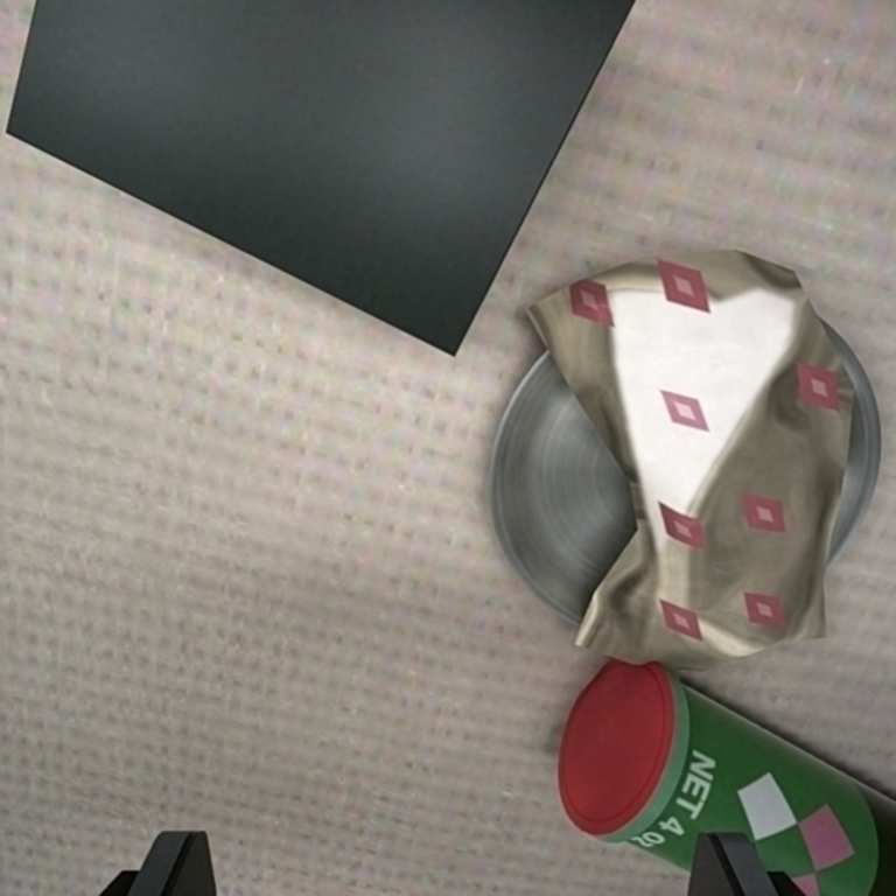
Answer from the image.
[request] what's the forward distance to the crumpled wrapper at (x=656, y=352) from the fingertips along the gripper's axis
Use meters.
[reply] Close to 0.103 meters.
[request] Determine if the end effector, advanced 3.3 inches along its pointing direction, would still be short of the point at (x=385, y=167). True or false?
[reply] false
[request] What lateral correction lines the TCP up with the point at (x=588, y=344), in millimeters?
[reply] 43 millimeters to the right.
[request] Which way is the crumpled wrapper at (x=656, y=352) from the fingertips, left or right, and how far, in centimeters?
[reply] I'd say 6.4 centimeters to the right.
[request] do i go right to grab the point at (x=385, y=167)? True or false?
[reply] false
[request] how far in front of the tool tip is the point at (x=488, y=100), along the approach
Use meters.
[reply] Something like 0.059 meters.
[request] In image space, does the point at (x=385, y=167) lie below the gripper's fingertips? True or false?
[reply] False.
